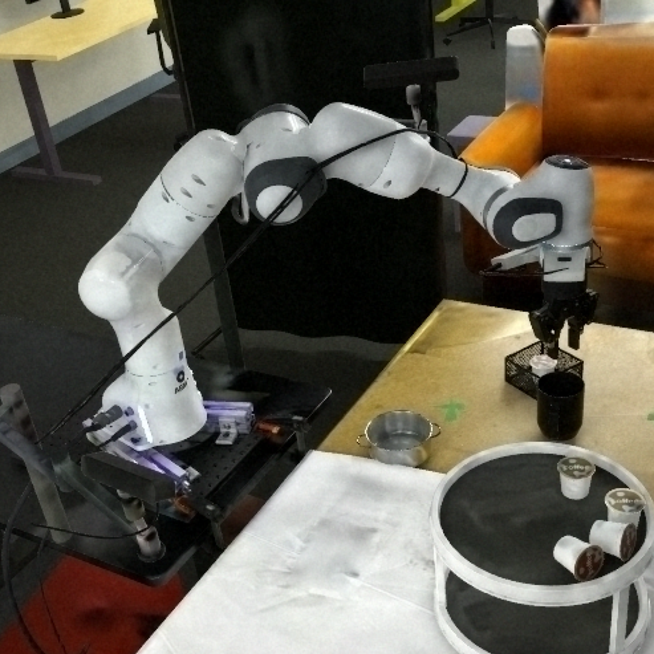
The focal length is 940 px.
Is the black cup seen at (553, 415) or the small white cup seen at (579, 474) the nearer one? the small white cup
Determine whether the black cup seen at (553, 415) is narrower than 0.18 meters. yes
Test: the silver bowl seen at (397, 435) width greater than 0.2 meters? no
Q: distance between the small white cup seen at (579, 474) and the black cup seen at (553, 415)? 0.3 meters
